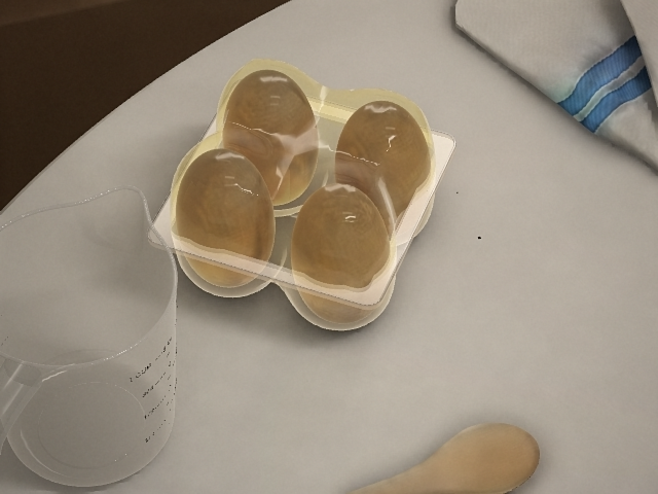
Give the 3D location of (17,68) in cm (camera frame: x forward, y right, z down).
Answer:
(142.1, -18.6, -10.7)

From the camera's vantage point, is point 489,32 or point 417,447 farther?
point 489,32

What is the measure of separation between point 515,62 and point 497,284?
126mm

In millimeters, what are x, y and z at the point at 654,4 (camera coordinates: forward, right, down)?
(1071, 147, -109)

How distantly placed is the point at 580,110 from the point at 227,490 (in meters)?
0.246

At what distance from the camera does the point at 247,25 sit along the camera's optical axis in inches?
43.02

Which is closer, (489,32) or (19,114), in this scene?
(489,32)

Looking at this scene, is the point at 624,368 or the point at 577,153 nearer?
the point at 624,368

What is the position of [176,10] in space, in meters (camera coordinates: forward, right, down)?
(1.421, -0.091, -0.141)

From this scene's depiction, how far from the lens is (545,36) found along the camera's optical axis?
1071mm

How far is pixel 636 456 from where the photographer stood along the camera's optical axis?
92.7 cm

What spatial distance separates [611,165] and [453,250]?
8.4 cm

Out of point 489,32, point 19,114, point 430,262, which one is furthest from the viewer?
point 19,114

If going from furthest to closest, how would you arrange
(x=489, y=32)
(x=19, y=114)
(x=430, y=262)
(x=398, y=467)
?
(x=19, y=114), (x=489, y=32), (x=430, y=262), (x=398, y=467)

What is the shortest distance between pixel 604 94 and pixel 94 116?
0.509 metres

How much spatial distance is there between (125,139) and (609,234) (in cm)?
21.6

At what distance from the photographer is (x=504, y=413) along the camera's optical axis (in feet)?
3.090

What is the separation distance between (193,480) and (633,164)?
0.247m

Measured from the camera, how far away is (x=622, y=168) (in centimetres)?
102.8

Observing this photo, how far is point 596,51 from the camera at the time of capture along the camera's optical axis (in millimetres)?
1060

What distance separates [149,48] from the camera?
4.717ft

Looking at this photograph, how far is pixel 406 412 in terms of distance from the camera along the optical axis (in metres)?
0.943

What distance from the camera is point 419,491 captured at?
2.992 ft
